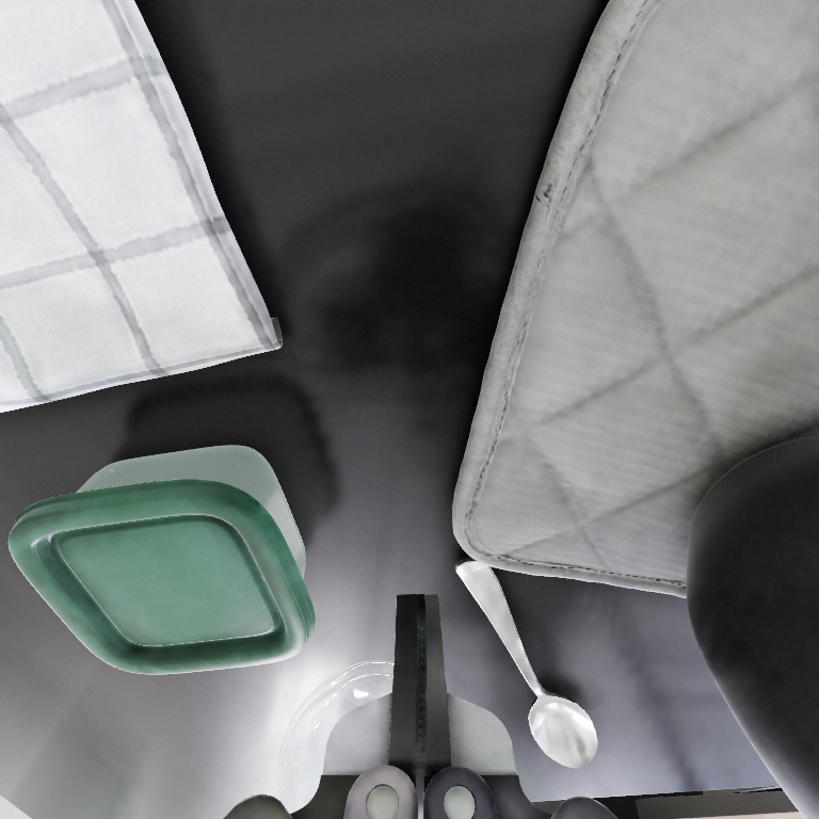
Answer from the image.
> Using the camera on my hand, how far up or down is the surface at column 107, row 692 from where I point?
[a] 6.5 in down
[b] 6.5 in up
[a] 6.5 in down
> Up or down, and how much, to bring the fingers in line with the silver spoon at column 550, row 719 in the wrist camera picture?
[a] 7.3 in up
[b] 7.3 in down
[b] 7.3 in down
> How far from the tips of my gripper is the surface at column 551, row 669?
[a] 6.9 in
[b] 3.5 in
[c] 1.8 in
[a] 6.9 in
